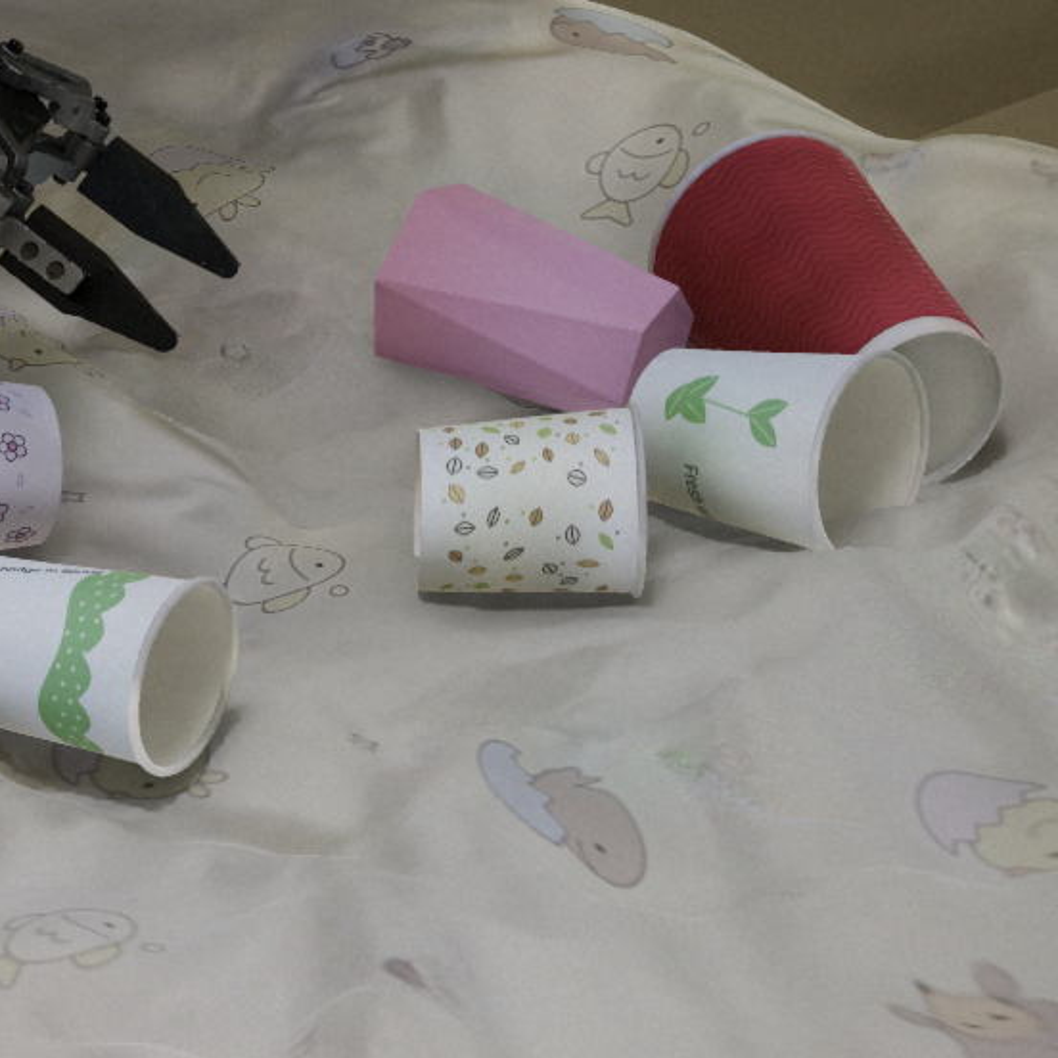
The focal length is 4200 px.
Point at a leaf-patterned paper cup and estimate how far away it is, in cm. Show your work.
Location: (535, 478)
Opposite edges: (530, 417), (530, 592)
Apparent span = 592 - 417 = 175 px
Real span ≈ 5.7 cm
Depth = focal length · real span / apparent span = 4200 · 5.7 / 175 = 136.8 cm
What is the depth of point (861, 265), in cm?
144.6
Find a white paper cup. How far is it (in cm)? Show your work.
Location: (12, 618)
Opposite edges: (64, 743), (83, 567)
Apparent span = √((83 - 64)² + (743 - 567)²) = 177 px
Real span ≈ 5.4 cm
Depth = focal length · real span / apparent span = 4200 · 5.4 / 177 = 128.1 cm
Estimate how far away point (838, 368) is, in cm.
137.0
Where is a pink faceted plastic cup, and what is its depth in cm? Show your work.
Location: (529, 338)
Opposite edges: (493, 389), (568, 234)
Apparent span = √((568 - 493)² + (389 - 234)²) = 172 px
Real span ≈ 6.0 cm
Depth = focal length · real span / apparent span = 4200 · 6.0 / 172 = 146.5 cm
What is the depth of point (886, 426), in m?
1.415
